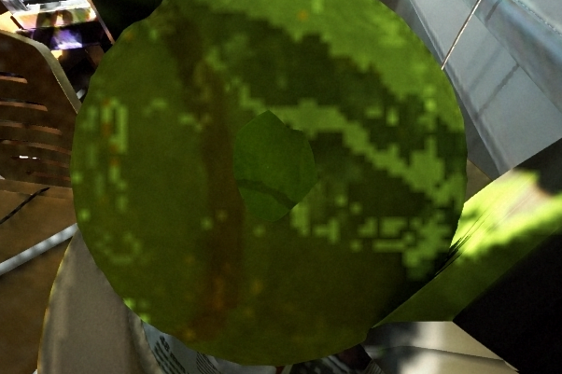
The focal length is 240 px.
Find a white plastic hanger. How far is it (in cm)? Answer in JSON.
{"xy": [22, 256], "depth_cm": 15.9}
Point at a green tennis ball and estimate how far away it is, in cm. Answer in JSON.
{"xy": [203, 194], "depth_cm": 1.8}
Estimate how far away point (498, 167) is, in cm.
19.8
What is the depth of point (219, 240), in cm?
1.9
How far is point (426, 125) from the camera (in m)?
0.021
